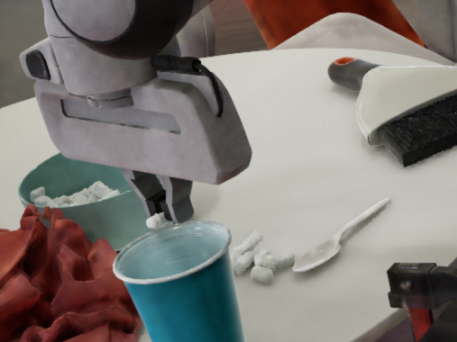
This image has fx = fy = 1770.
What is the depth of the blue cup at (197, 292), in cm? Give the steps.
True size: about 7.8 cm
Edge pixels: (133, 302), (236, 287)
Size in pixels = sqrt((236 - 133)^2 + (302 - 287)^2) = 104 px
Depth = focal length * true size / size in pixels = 1770 * 7.8 / 104 = 132.8 cm
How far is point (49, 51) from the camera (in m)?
1.276
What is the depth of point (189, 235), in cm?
137.8
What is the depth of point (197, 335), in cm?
132.4
